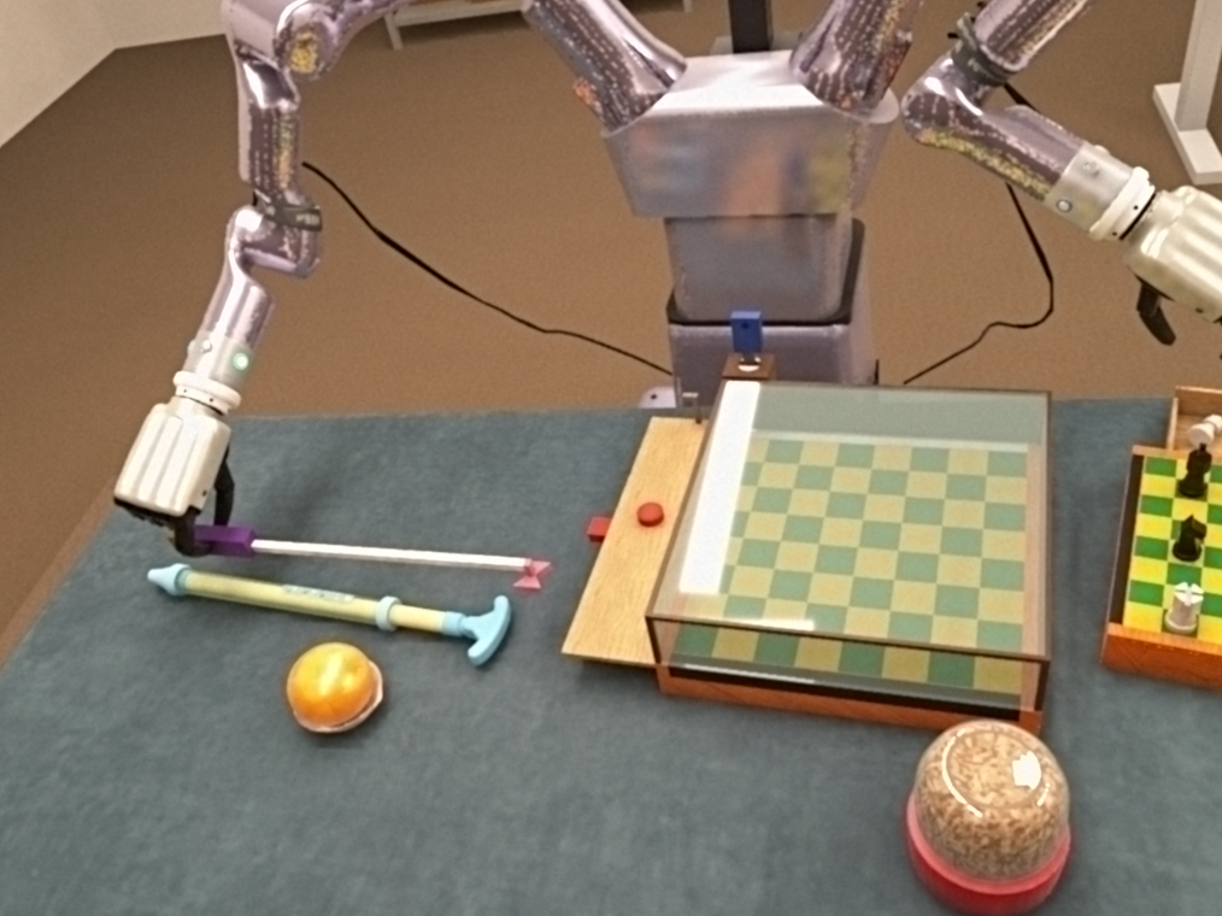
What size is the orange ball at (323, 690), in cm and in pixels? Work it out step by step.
True size ~ 7.5 cm
Opposite edges: (299, 715), (361, 653)
Size in the image = sqrt((361 - 299)**2 + (715 - 653)**2) = 88 px
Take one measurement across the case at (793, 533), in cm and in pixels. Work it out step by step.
True size ~ 40.2 cm
Opposite edges: (615, 510), (1050, 567)
Size in the image = sqrt((1050 - 615)**2 + (567 - 510)**2) = 439 px
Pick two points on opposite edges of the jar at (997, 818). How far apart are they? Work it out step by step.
True size ~ 11.2 cm
Opposite edges: (906, 818), (1067, 818)
Size in the image = 1067 - 906 = 161 px
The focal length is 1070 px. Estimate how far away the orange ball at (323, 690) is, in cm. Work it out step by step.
Depth = focal length * true size / size in the image = 1070 * 7.5 / 88 = 91.2 cm
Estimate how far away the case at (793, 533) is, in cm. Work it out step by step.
Depth = focal length * true size / size in the image = 1070 * 40.2 / 439 = 98.0 cm
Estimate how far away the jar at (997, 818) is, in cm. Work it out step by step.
Depth = focal length * true size / size in the image = 1070 * 11.2 / 161 = 74.4 cm
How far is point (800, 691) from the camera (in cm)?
87.7
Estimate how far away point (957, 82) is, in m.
0.870
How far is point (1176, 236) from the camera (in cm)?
85.3
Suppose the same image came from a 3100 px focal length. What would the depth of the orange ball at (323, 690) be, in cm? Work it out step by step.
Depth = focal length * true size / size in the image = 3100 * 7.5 / 88 = 264.2 cm
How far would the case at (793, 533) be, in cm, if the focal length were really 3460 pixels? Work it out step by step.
Depth = focal length * true size / size in the image = 3460 * 40.2 / 439 = 316.8 cm
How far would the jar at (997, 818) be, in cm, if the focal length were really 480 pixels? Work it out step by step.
Depth = focal length * true size / size in the image = 480 * 11.2 / 161 = 33.4 cm
